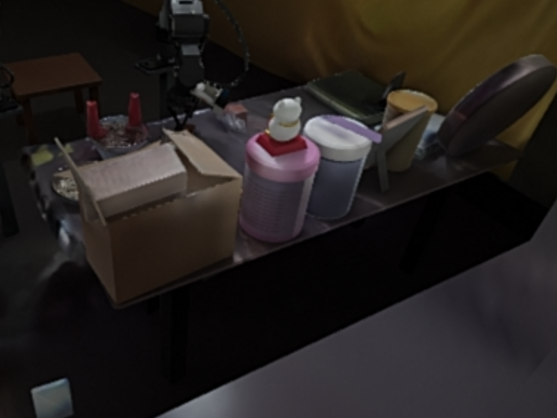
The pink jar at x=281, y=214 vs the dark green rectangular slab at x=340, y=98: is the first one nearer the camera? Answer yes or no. Yes
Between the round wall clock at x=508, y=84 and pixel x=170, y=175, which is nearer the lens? Pixel x=170, y=175
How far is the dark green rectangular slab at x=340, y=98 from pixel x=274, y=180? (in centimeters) 64.9 cm
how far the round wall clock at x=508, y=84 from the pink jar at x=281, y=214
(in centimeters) 56.1 cm
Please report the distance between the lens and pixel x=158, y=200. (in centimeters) 75.7 cm
